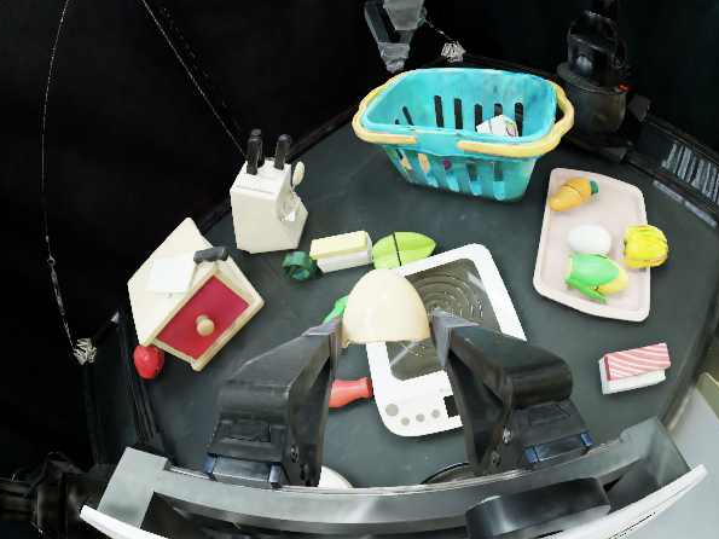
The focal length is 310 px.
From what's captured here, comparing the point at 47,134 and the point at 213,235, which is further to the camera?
the point at 213,235

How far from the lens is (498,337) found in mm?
100

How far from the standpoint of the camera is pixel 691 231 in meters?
0.26

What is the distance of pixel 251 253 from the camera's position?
0.49 meters

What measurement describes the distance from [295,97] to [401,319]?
582 millimetres

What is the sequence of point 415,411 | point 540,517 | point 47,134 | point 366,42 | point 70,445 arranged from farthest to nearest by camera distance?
point 366,42 > point 70,445 > point 47,134 > point 415,411 > point 540,517

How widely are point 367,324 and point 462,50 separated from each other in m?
0.85

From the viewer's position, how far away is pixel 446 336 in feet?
0.40

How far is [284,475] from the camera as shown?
2.42 inches

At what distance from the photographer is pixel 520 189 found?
35.3 centimetres

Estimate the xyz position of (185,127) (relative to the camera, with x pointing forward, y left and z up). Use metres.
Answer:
(0.462, 0.312, 0.253)

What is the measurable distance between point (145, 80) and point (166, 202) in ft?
0.77

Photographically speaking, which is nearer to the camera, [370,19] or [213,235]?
[370,19]

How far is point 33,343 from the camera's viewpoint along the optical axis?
0.38 m

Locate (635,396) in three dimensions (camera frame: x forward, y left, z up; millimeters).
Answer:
(213, -279, -130)

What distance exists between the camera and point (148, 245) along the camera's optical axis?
0.54 m

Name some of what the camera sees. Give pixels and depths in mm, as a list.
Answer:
- house-shaped wooden box (206, 302): 371 mm
- yellow block (318, 249): 408 mm
- toy kitchen knife (254, 144): 353 mm

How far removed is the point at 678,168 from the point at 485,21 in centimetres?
54.0
